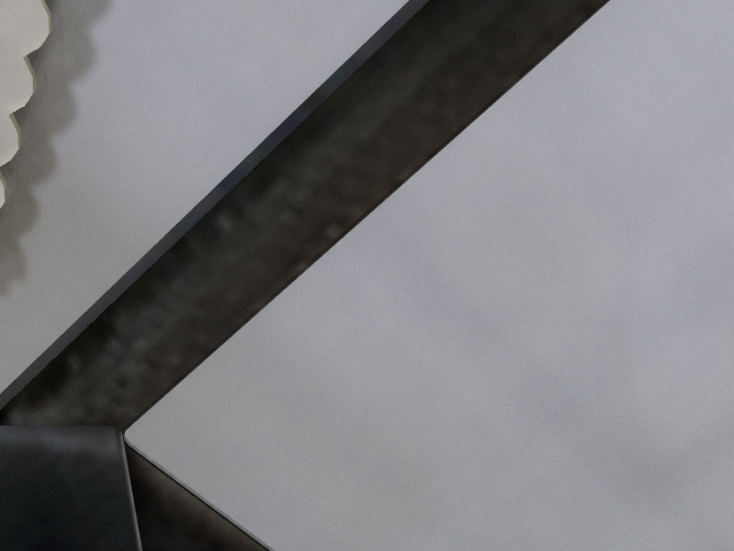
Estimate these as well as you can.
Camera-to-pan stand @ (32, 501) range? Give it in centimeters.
12.2
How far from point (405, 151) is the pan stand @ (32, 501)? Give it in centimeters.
5.9
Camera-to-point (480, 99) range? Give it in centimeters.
11.7
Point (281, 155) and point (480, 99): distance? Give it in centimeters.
2.3
